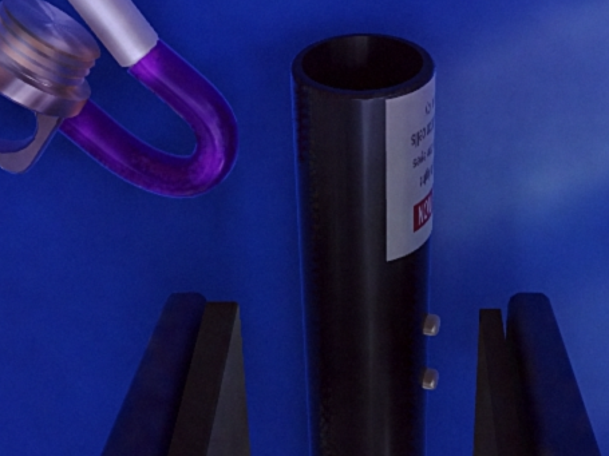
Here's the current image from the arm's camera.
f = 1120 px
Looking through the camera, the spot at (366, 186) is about 99 mm away.
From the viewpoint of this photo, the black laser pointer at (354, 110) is 95 mm away.
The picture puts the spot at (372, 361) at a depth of 109 mm.
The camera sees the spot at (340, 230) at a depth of 102 mm.
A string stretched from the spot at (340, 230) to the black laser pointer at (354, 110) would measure 12 mm.
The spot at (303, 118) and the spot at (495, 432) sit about 31 mm from each other.
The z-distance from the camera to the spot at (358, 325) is 107 mm.
